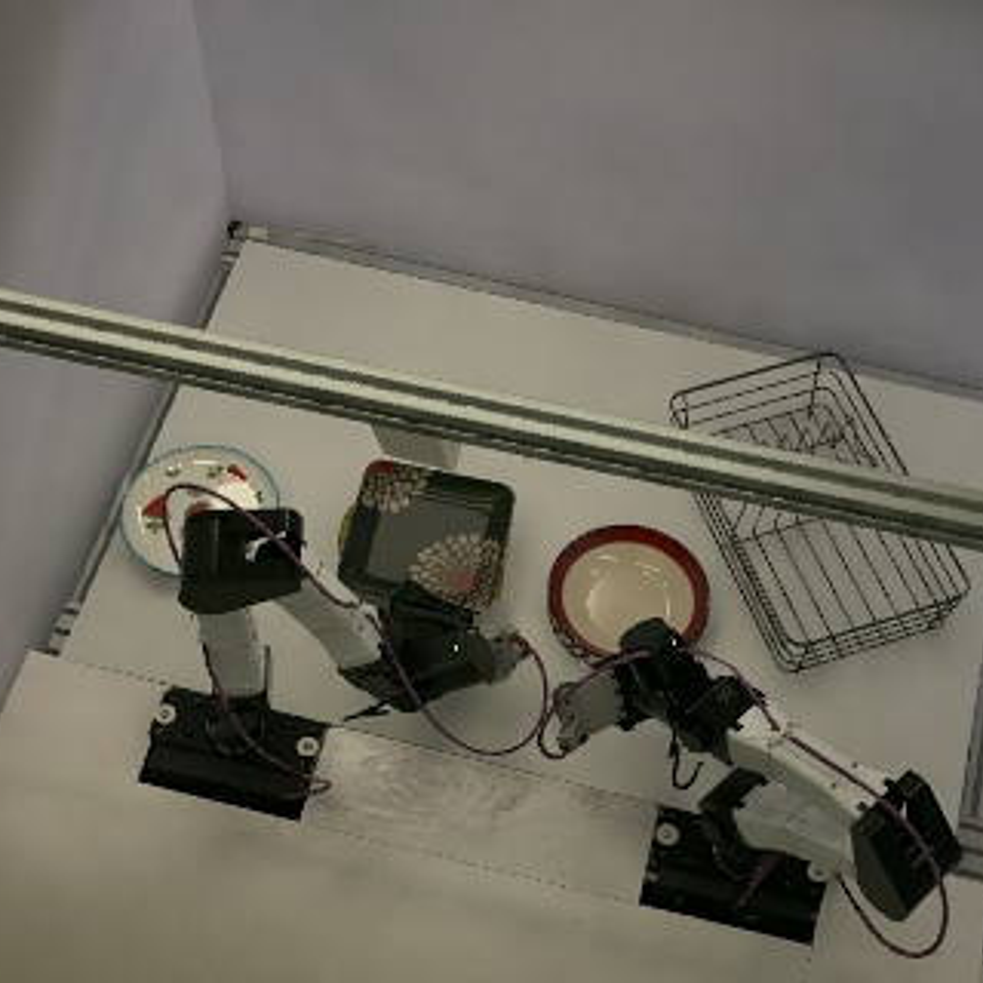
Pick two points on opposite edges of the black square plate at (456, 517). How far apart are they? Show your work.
Actual size: about 19.3 cm
Opposite edges: (350, 521), (503, 552)
Size in pixels = sqrt((503 - 350)^2 + (552 - 521)^2) = 156 px
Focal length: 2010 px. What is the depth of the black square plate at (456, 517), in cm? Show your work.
Depth = focal length * actual size / size in pixels = 2010 * 19.3 / 156 = 248.7 cm
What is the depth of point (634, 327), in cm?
278.4
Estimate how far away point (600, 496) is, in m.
2.62
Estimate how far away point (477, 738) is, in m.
2.41
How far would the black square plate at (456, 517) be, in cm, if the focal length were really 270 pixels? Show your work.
Depth = focal length * actual size / size in pixels = 270 * 19.3 / 156 = 33.4 cm
